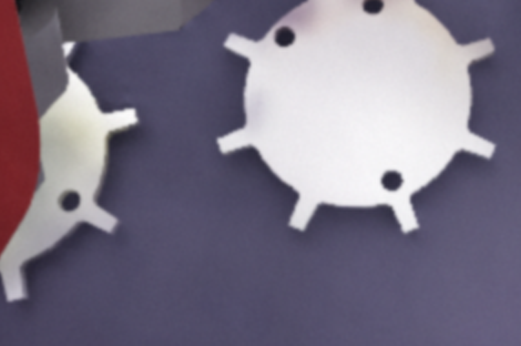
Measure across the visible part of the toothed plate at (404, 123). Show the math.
True size ~ 3.4 cm
Edge pixels: (246, 98), (469, 103)
Size in the image = sqrt((469 - 246)**2 + (103 - 98)**2) = 223 px
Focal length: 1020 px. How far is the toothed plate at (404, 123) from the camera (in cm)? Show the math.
Depth = focal length * true size / size in the image = 1020 * 3.4 / 223 = 15.6 cm
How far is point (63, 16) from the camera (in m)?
0.105
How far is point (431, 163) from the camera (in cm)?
15.4
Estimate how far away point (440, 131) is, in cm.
15.5
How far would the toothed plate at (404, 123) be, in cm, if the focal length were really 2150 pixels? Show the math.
Depth = focal length * true size / size in the image = 2150 * 3.4 / 223 = 32.8 cm
